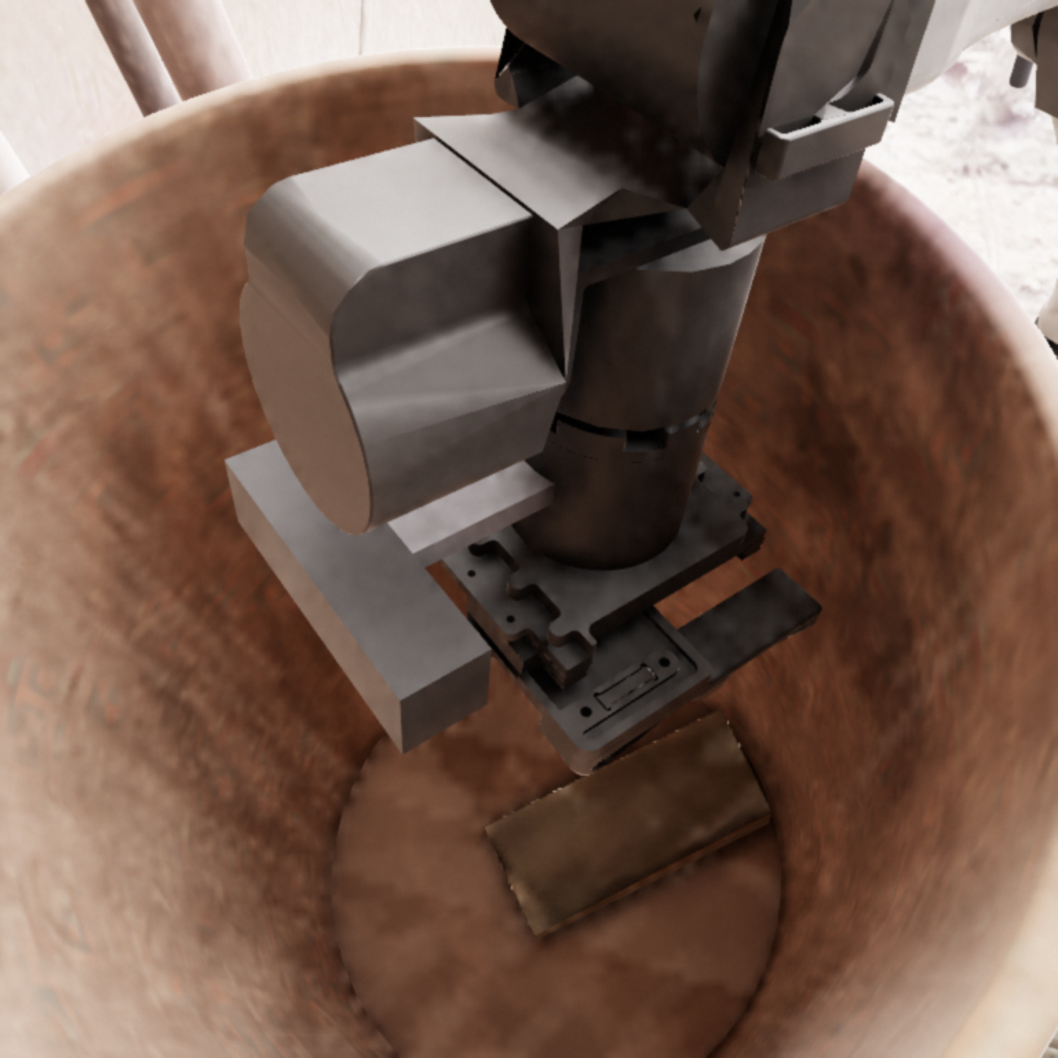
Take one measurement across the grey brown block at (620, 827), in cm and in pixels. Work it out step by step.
Real size ~ 14.8 cm
Opposite edges: (509, 883), (749, 763)
Apparent size = sqrt((749 - 509)**2 + (883 - 763)**2) = 268 px
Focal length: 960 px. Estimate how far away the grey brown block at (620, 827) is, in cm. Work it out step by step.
Depth = focal length * real size / apparent size = 960 * 14.8 / 268 = 53.0 cm
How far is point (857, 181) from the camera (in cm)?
24.0
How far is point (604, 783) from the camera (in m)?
0.54
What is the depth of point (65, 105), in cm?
116.7
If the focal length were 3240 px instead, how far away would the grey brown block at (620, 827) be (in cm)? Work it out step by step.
Depth = focal length * real size / apparent size = 3240 * 14.8 / 268 = 178.9 cm
